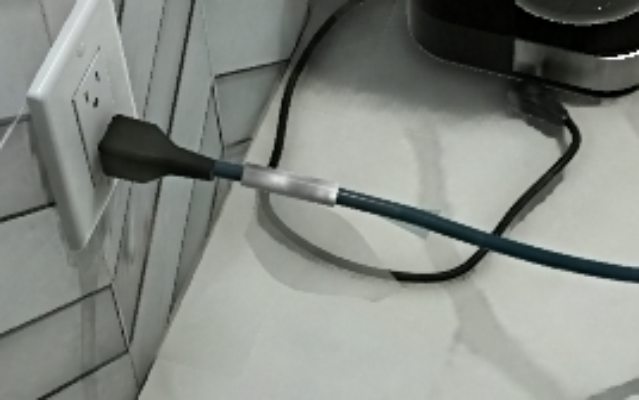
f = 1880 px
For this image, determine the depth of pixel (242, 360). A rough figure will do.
109 centimeters.
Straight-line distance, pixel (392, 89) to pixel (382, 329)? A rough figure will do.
18 centimeters.
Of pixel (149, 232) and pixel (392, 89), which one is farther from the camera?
Pixel (392, 89).
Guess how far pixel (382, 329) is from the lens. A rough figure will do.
110 centimeters.
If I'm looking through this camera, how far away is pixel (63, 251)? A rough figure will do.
92 centimeters.
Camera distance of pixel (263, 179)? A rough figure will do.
90 centimeters.
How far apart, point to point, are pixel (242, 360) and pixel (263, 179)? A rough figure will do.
22 centimeters.
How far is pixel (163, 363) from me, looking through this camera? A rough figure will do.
110 centimeters.
